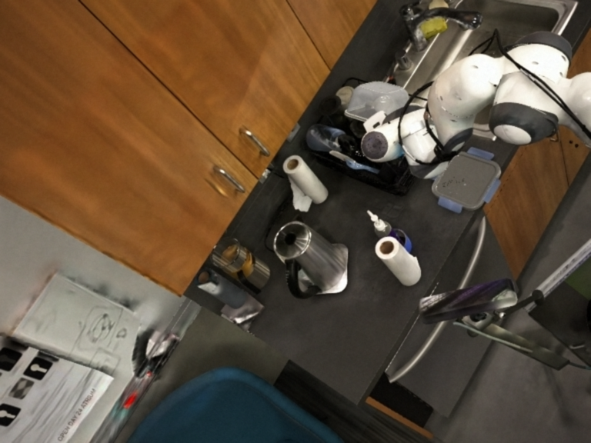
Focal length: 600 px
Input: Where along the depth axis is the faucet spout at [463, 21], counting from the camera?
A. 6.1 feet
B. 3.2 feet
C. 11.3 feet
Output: A
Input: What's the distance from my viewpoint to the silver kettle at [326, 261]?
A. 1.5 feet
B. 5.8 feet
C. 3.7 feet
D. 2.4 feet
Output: B
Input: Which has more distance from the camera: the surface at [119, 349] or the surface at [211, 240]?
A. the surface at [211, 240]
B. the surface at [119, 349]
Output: B
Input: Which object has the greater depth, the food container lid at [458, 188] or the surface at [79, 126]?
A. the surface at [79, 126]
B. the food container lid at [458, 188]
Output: B
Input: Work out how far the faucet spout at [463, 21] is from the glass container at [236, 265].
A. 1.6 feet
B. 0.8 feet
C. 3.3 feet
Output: C
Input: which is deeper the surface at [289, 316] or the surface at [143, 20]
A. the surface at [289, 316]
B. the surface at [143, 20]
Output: A
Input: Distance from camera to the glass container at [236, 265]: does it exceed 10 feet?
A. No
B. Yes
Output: A
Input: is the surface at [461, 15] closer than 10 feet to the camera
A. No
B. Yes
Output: B
